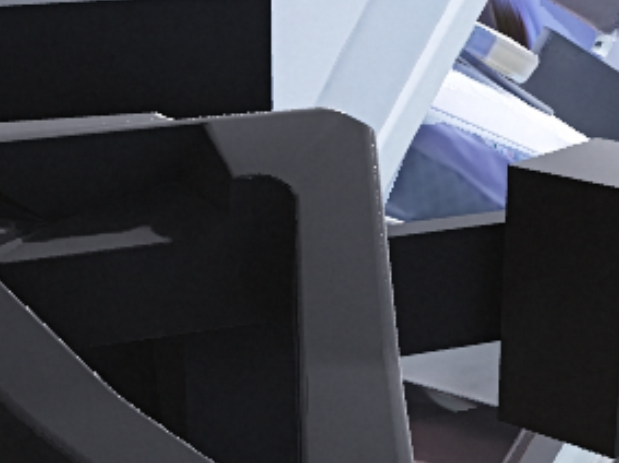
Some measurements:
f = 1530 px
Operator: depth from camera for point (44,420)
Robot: 13.2 cm.
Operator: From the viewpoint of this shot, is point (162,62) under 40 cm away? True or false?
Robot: True.
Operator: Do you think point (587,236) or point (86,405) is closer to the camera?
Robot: Point (86,405).
